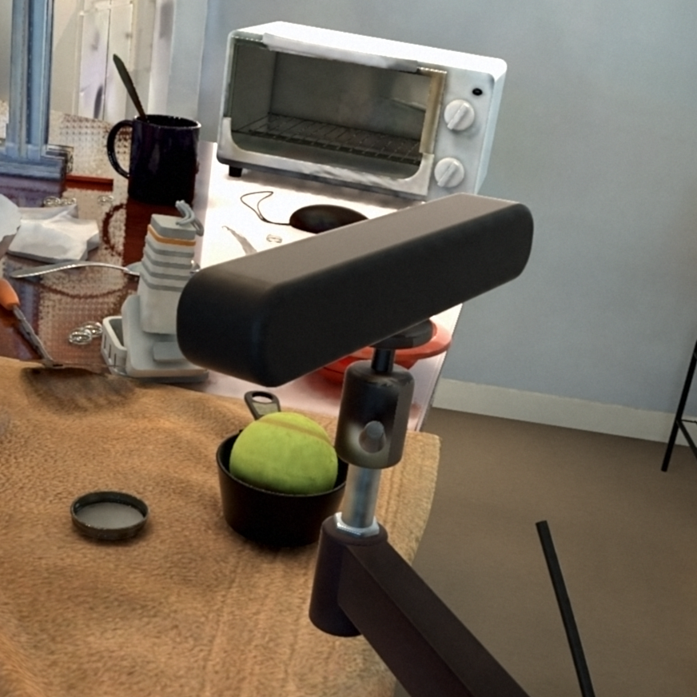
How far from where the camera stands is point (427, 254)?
1.192ft

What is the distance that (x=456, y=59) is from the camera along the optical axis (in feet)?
5.066

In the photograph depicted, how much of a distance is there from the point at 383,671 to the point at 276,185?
107.7 cm

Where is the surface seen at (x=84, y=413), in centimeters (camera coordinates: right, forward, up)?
(-18.3, 77.1, -4.5)

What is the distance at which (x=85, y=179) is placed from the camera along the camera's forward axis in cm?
141.0

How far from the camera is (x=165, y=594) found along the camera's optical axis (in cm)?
58.0

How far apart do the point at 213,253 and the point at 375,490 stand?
832 mm

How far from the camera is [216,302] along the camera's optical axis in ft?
0.998

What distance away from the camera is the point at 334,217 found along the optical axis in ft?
4.378

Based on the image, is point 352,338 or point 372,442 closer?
point 352,338

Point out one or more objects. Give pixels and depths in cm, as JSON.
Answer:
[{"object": "toaster oven", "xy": [347, 138], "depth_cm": 149.6}, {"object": "dark mug", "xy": [158, 171], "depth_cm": 134.1}, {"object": "metal spatula", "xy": [9, 295], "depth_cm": 95.4}]

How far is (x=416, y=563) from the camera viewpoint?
218.5 centimetres

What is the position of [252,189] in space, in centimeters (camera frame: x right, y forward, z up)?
(-12.9, 151.2, 21.5)

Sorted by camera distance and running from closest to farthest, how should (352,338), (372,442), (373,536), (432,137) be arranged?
(352,338) → (372,442) → (373,536) → (432,137)

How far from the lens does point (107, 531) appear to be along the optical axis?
24.40 inches

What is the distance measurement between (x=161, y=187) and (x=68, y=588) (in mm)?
841

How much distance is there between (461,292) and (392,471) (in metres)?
0.384

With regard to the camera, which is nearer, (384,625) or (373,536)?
(384,625)
